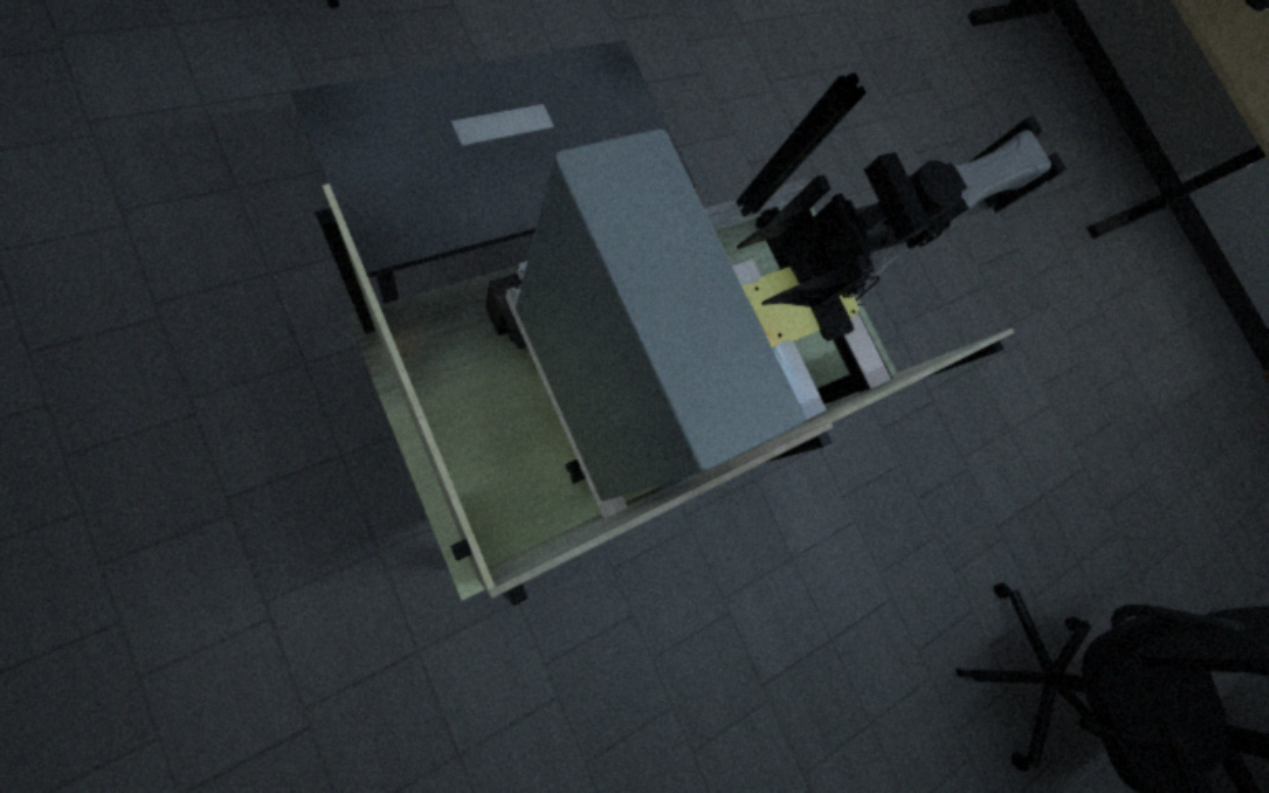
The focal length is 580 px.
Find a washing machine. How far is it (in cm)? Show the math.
Pixel: (640, 389)
Edges: (560, 152), (708, 470)
Size in pixels = sqrt((708 - 560)^2 + (470 - 152)^2) = 351 px
Physical size: about 37.4 cm
Depth = focal length * physical size / size in pixels = 580 * 37.4 / 351 = 61.8 cm
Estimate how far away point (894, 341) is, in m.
2.44
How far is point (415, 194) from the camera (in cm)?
120.5
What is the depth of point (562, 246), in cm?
70.9
